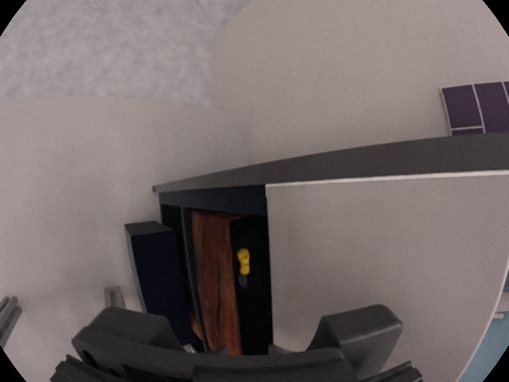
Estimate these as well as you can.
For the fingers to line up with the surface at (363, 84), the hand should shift 22 cm to the right.
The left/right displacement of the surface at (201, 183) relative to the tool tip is 5 cm to the left.
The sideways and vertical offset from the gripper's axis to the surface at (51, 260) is 42 cm to the left and 4 cm down.
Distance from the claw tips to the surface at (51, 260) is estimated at 44 cm.
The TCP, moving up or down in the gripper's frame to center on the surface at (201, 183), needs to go 11 cm up.
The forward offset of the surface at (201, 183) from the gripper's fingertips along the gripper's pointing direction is 12 cm.
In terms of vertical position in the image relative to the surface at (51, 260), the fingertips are further down.
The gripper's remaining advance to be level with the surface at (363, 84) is 23 cm.
